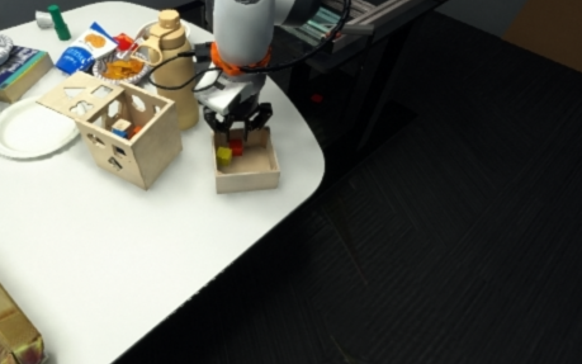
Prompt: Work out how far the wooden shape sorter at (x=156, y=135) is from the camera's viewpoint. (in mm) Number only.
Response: 604

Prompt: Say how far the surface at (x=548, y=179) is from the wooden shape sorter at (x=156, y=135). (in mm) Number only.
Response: 2028

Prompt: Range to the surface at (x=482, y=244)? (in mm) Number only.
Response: 1622

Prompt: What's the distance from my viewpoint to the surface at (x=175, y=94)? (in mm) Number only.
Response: 677

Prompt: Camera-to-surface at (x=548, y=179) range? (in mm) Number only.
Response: 1932

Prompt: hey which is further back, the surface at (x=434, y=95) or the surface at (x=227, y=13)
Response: surface at (x=434, y=95)

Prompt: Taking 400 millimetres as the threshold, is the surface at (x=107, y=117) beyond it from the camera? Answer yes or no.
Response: yes

